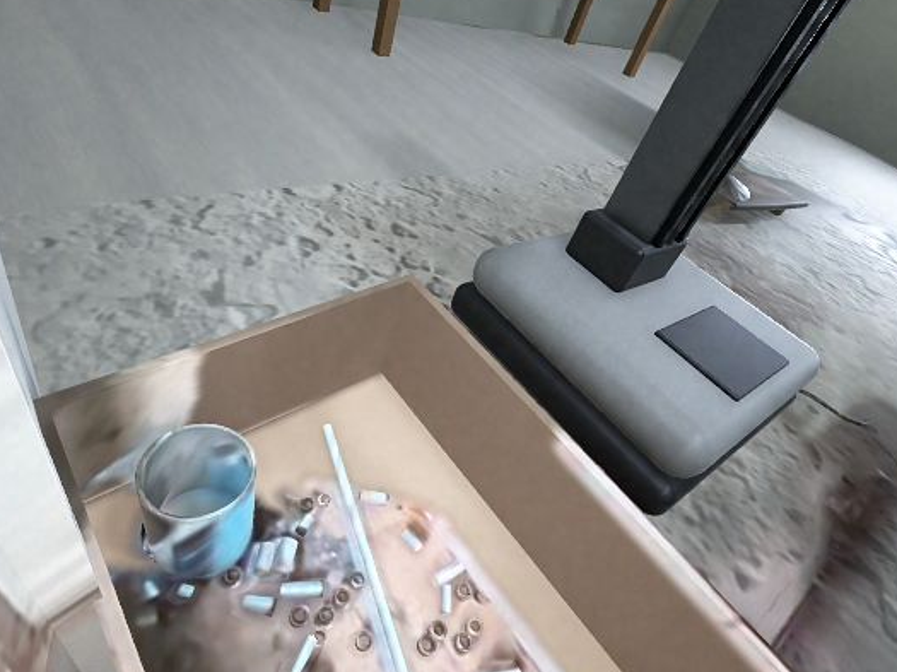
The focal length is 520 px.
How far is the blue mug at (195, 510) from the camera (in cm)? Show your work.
True size ≈ 16.7 cm
Opposite edges: (195, 424), (195, 577)
Size in the image = 577 − 424 = 153 px
Distance from the camera = focal length × true size ÷ size in the image = 520 × 16.7 ÷ 153 = 56.8 cm
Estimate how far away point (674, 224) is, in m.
0.794
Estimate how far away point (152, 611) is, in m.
0.532
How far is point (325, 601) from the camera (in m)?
0.583
